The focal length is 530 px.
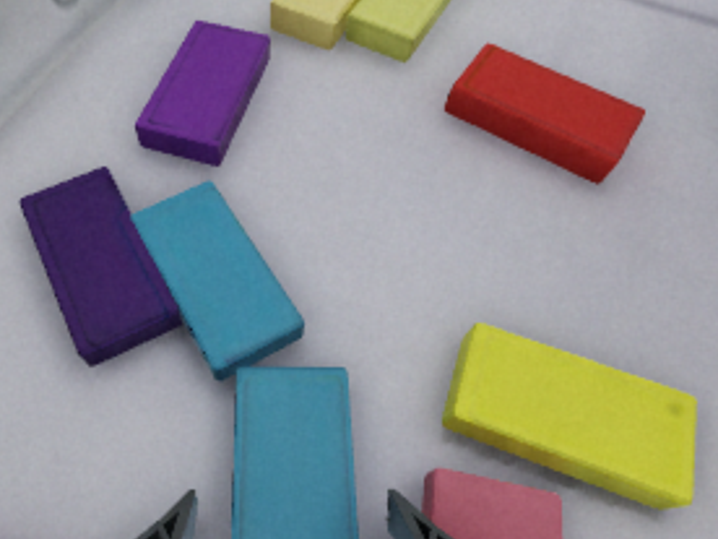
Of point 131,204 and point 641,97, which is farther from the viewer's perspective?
point 641,97

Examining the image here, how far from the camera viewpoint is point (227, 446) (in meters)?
0.142

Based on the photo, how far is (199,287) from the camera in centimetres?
15.1

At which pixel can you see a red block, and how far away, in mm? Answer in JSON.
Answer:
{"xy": [547, 113], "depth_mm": 207}

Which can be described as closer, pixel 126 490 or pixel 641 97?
pixel 126 490

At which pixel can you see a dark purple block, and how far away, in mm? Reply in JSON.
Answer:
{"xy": [105, 300], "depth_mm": 144}

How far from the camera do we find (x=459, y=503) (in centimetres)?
13.5

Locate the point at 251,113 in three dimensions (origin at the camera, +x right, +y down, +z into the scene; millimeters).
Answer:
(-45, -60, 204)

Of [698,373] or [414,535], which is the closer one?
[414,535]

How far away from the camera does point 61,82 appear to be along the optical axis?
0.198 m

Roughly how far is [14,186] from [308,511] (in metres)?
0.149

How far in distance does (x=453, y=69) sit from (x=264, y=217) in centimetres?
10.6

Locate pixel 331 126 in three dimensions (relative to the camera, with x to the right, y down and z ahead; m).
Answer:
(-0.014, -0.054, 0.207)

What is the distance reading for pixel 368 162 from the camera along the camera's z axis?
200 millimetres

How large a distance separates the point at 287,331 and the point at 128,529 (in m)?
0.067

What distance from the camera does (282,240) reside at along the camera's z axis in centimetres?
17.8

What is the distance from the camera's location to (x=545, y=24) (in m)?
0.253

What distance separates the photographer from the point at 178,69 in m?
0.194

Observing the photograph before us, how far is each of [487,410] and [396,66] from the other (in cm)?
14.6
